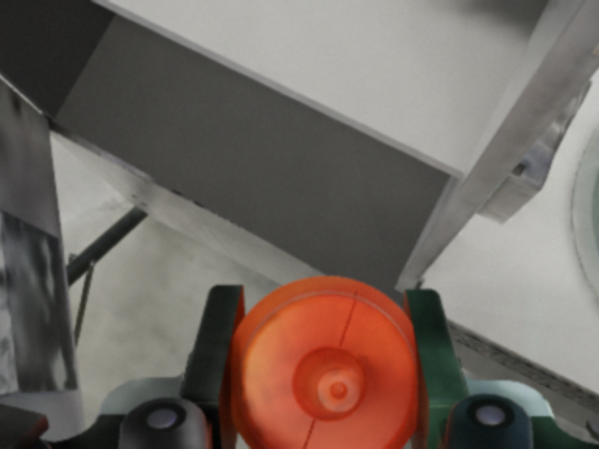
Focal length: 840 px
Q: From the camera, how far is the red ketchup bottle at (x=351, y=396) (cm)? Leave out the unit.
A: 11.8
Q: does the spot at pixel (x=194, y=409) sit further than 10 centimeters away from the lens
A: Yes.
Q: Has the spot at pixel (x=117, y=231) got more than 40 centimeters of space between it and the camera?
A: Yes.
Q: Distance between the red ketchup bottle at (x=351, y=396) and the spot at pixel (x=590, y=251) please
[cm] Leave out the unit.
A: 33.3
Q: Check the photo: how much farther is the spot at pixel (x=421, y=56) than the spot at pixel (x=492, y=420) (cm)? Leave out the unit.
A: 16.1
Q: Report the depth value at the spot at pixel (x=590, y=251). [cm] Leave out the unit.
A: 42.0
Q: Is the spot at pixel (x=470, y=284) more distant from the camera than 100 centimeters?
A: No.
Q: how far away is the spot at pixel (x=150, y=412) from the camera in this shot
[cm] Leave out the unit.
A: 12.0
